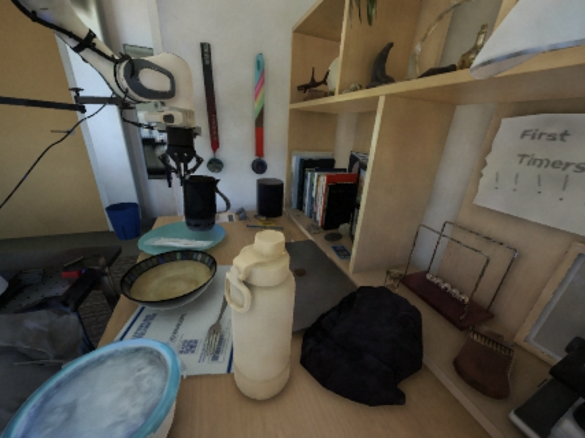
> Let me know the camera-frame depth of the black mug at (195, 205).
72.3 cm.
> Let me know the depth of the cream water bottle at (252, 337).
29.4 cm.
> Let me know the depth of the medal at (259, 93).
104.1 cm.
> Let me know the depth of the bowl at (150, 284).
54.7 cm.
